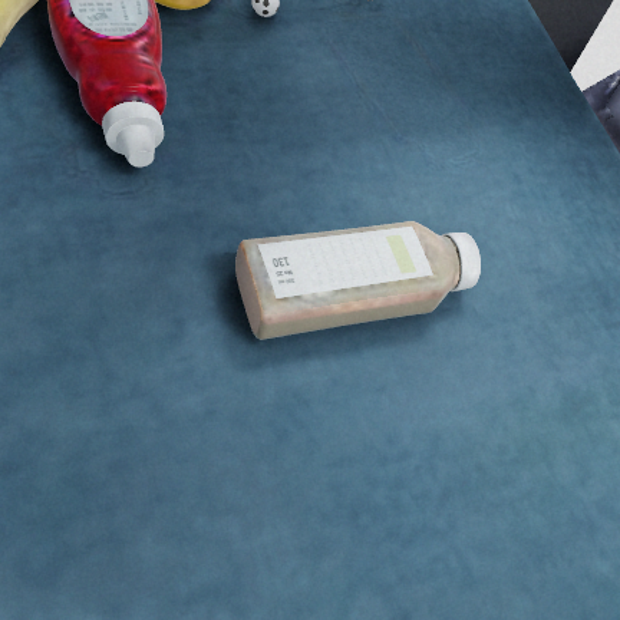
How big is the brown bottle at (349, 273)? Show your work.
Real size ≈ 15.1 cm
Endpoints: (239, 292), (459, 256)
Apparent size = sqrt((459 - 239)^2 + (292 - 256)^2) = 223 px
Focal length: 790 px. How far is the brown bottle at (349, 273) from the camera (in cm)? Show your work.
Depth = focal length * real size / apparent size = 790 * 15.1 / 223 = 53.5 cm
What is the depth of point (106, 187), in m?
0.541
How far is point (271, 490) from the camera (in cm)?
45.9
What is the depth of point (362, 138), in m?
0.633
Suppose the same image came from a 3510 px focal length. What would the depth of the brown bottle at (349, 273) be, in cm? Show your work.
Depth = focal length * real size / apparent size = 3510 * 15.1 / 223 = 237.7 cm
